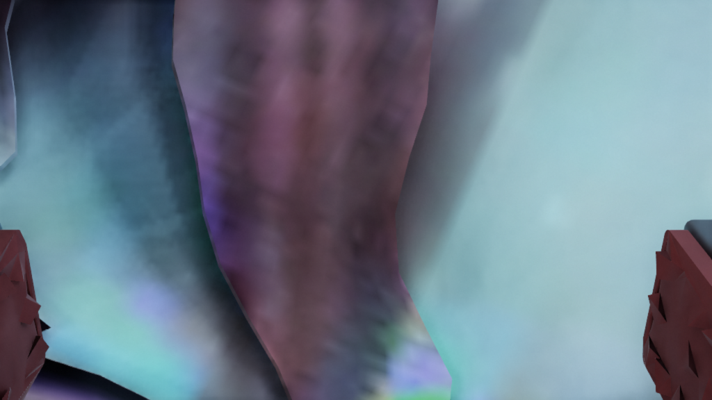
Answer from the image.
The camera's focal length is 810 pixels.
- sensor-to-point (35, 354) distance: 3.4 inches
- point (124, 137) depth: 5.4 inches
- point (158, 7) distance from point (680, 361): 4.2 inches
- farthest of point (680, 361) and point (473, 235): point (473, 235)
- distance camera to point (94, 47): 5.6 inches
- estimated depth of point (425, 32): 4.8 inches
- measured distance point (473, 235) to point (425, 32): 1.3 inches
